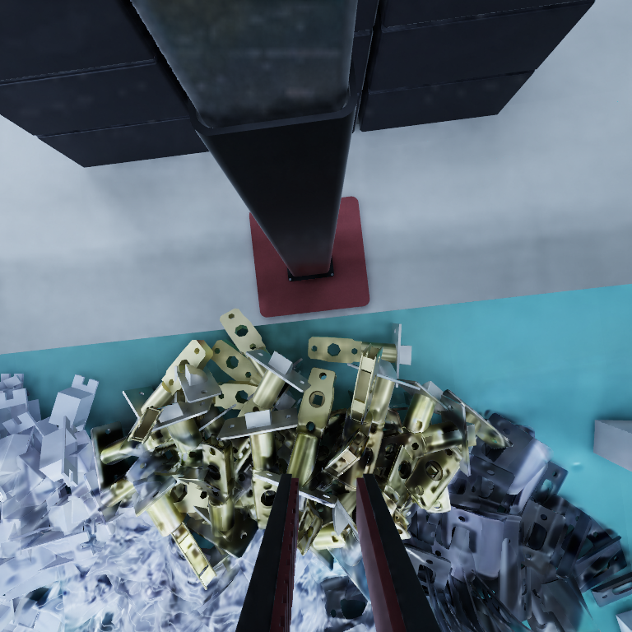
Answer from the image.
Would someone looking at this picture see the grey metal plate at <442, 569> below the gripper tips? Yes.
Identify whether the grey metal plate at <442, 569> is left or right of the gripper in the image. My answer: right.
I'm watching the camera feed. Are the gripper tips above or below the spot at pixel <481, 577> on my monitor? In the photo, the gripper tips are above the spot at pixel <481, 577>.
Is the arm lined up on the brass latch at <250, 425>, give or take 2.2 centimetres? no
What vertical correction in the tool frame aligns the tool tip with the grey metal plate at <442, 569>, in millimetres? It's 138 millimetres down in the gripper's frame.
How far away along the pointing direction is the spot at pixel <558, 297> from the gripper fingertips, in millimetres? Approximately 141 millimetres.
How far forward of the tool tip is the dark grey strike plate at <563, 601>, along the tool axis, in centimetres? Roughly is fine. Around 11 centimetres to go.
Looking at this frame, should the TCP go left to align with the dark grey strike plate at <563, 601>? no
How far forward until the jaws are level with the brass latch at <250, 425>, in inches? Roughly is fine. I'd say 3 inches.
